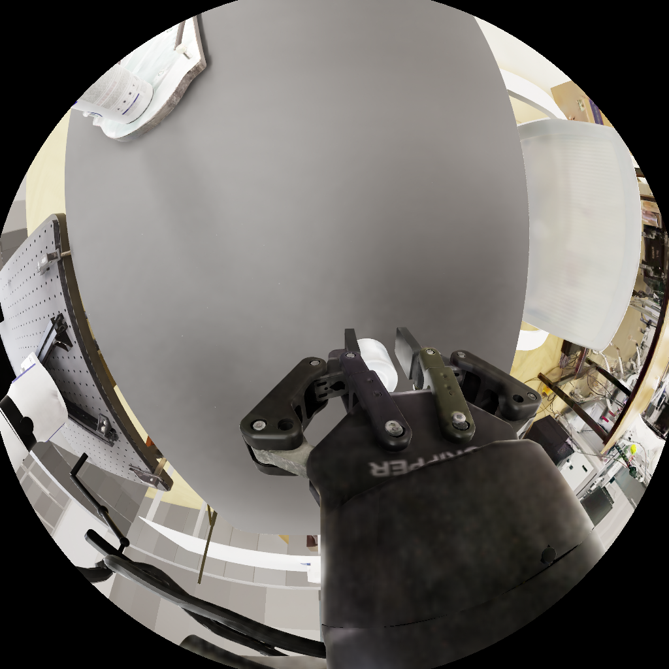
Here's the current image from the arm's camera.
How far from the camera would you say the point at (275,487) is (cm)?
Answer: Around 41.7 cm
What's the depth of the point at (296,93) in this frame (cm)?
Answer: Around 16.0 cm
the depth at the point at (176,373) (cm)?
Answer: Around 29.4 cm
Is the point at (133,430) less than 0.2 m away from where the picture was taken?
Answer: No
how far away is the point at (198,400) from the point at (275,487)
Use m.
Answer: Around 0.254 m
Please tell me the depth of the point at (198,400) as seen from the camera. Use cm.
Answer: Around 31.5 cm
